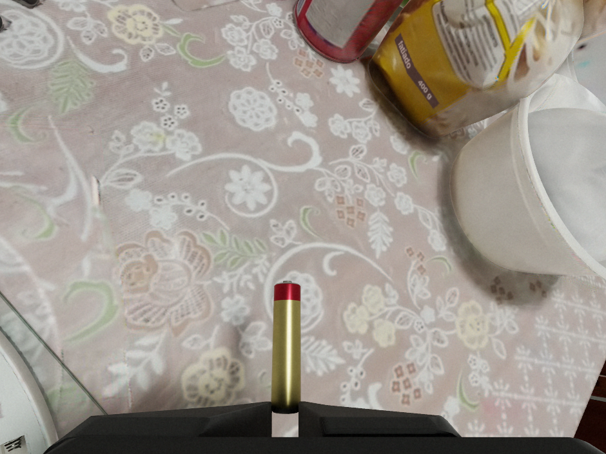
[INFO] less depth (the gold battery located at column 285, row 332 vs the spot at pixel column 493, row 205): the gold battery located at column 285, row 332
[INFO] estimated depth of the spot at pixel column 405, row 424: 0.043 m
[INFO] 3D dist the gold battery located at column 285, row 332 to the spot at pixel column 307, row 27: 0.269 m
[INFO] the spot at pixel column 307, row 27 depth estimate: 0.281 m
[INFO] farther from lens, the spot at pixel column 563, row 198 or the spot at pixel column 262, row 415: the spot at pixel column 563, row 198
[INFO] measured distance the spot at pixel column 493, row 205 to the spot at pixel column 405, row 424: 0.261 m
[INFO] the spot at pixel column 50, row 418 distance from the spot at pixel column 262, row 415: 0.128 m
